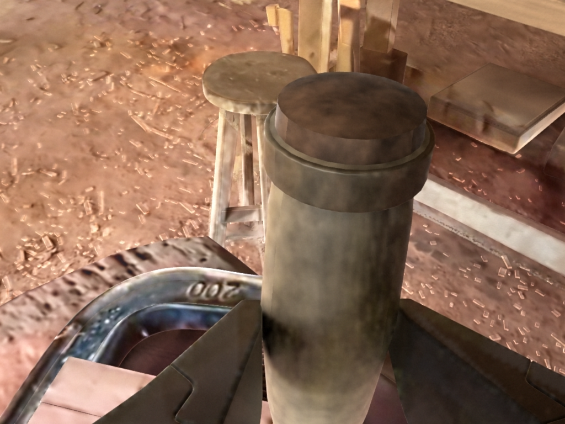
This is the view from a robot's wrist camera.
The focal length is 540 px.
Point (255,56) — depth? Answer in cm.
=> 113.2 centimeters.
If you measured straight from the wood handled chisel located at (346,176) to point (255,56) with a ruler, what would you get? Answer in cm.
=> 110.9 centimeters.
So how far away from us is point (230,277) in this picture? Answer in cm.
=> 35.7 centimeters.
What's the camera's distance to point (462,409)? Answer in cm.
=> 7.8 centimeters.
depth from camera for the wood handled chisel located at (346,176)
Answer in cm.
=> 7.2 centimeters.
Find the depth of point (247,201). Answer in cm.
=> 142.2 centimeters.
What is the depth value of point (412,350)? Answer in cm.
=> 9.5 centimeters.
